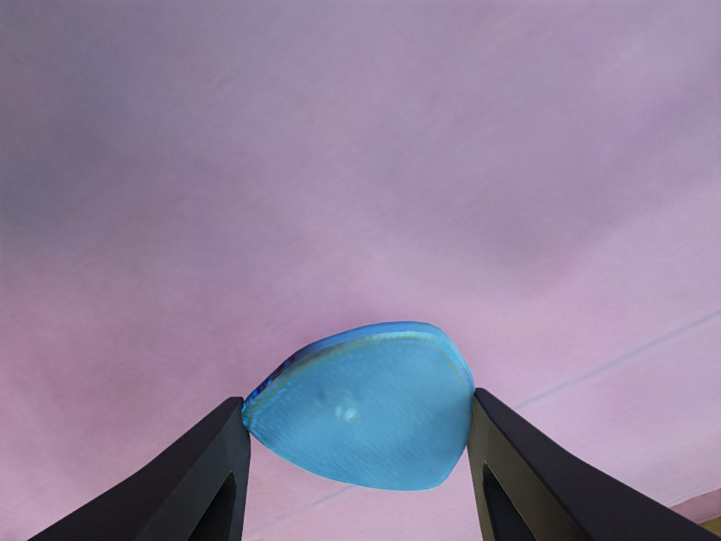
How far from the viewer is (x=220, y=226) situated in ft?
0.403

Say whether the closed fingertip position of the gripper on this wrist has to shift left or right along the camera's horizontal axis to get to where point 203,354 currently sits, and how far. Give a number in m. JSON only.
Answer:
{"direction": "left", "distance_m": 0.040}

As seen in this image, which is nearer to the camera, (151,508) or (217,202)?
(151,508)

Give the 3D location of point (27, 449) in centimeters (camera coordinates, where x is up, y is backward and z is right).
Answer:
(-5.3, -16.3, -9.8)

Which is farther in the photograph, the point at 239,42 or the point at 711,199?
the point at 711,199

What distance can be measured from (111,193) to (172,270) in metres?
0.022

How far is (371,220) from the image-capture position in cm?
12.3

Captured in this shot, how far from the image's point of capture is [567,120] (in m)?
0.111

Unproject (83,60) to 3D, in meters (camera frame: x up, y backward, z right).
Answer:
(0.039, -0.103, -0.051)

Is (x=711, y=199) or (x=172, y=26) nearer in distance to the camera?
(x=172, y=26)

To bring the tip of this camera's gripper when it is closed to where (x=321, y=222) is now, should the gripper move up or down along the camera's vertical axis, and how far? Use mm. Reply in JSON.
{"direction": "up", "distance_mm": 41}

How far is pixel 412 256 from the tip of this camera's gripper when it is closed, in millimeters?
38

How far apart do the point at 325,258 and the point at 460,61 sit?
0.051 metres

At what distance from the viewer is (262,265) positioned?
0.423ft

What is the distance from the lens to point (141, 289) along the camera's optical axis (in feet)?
0.433

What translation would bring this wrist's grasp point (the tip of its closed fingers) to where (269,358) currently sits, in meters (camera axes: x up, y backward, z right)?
(0.007, -0.032, -0.023)

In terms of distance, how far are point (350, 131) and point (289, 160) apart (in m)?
0.014

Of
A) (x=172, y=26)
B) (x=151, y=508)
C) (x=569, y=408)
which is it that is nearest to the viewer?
(x=151, y=508)

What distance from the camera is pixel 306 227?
124mm

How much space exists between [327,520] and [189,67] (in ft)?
0.490

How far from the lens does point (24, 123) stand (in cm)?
10.9

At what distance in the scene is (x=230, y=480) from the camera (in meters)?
0.101

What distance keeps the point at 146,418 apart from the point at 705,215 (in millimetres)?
152

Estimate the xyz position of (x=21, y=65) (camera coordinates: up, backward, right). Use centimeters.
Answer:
(3.8, -10.3, -6.3)

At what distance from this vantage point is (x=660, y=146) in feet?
0.377

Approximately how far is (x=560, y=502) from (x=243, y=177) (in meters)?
0.085

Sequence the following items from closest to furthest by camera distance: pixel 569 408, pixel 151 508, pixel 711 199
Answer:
pixel 151 508
pixel 711 199
pixel 569 408
